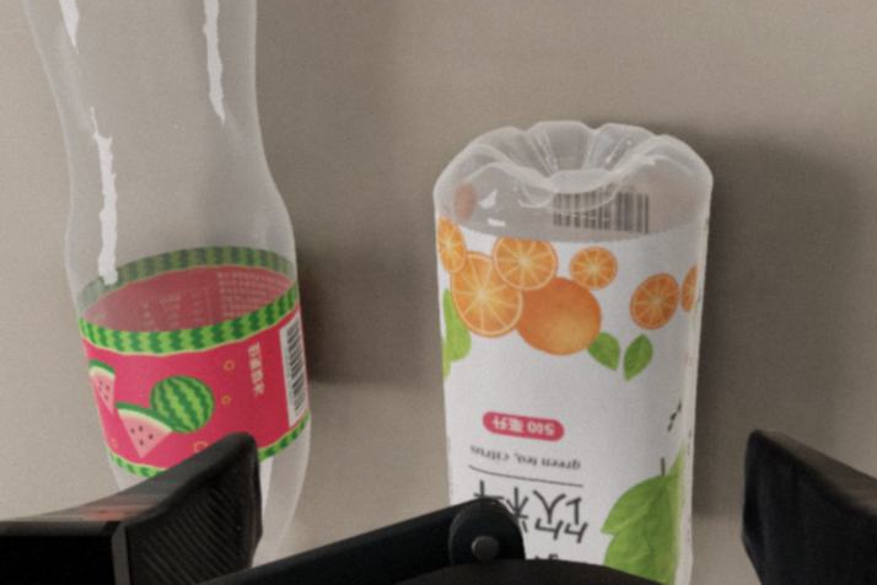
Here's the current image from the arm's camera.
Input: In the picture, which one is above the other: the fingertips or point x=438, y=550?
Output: The fingertips.
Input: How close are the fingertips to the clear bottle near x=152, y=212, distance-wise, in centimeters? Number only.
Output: 12.0
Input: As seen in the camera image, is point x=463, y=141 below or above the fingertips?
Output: Above.
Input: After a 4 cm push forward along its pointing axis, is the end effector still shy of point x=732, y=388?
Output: Yep.
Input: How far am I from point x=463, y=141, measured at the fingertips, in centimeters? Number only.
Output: 11.7
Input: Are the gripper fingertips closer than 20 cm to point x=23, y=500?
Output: Nope.
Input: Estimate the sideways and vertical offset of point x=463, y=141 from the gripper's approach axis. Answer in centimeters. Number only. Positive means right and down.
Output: -0.8, -5.4
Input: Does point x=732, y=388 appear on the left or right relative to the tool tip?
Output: right
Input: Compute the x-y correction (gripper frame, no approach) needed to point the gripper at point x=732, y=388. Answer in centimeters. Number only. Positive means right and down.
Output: 6.8, 1.4
